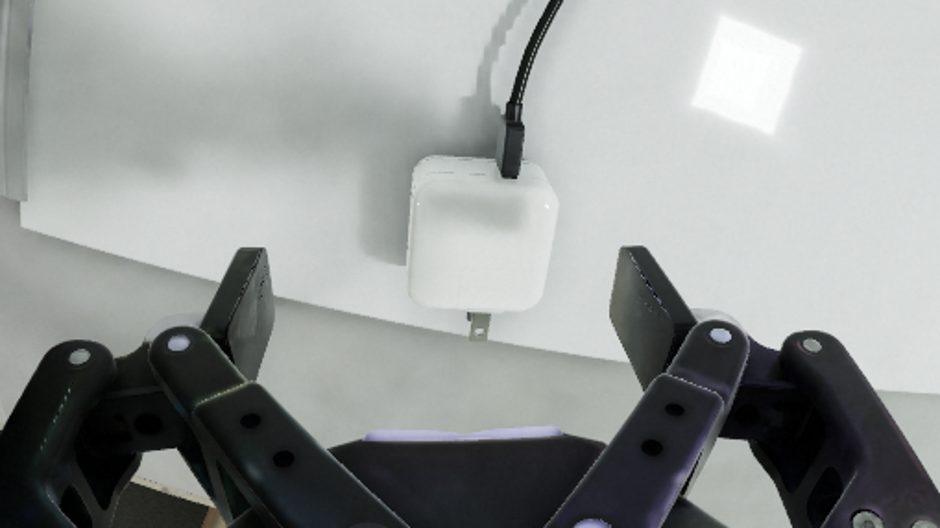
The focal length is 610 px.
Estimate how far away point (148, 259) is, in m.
0.217
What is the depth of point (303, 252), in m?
0.215
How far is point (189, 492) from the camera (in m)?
0.282
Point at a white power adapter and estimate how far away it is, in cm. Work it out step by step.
Location: (475, 244)
Endpoints: (408, 244), (550, 254)
Apparent size = √((550 − 408)² + (254 − 244)²) = 142 px
True size ≈ 4.4 cm
Depth = focal length × true size / apparent size = 610 × 4.4 / 142 = 18.9 cm
